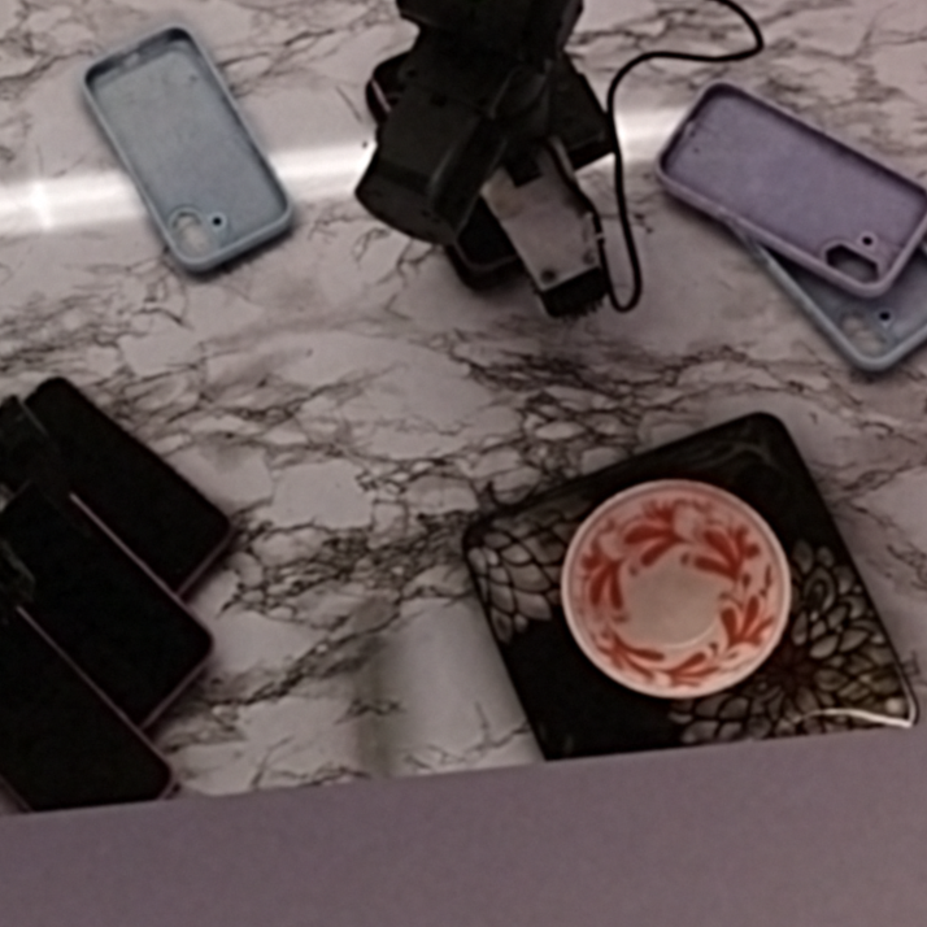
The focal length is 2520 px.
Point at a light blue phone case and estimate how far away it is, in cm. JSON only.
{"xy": [188, 103], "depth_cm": 150.0}
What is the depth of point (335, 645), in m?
1.382
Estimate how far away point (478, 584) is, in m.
1.361
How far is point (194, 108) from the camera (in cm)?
149.8
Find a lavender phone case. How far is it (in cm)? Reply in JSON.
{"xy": [769, 196], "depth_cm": 143.8}
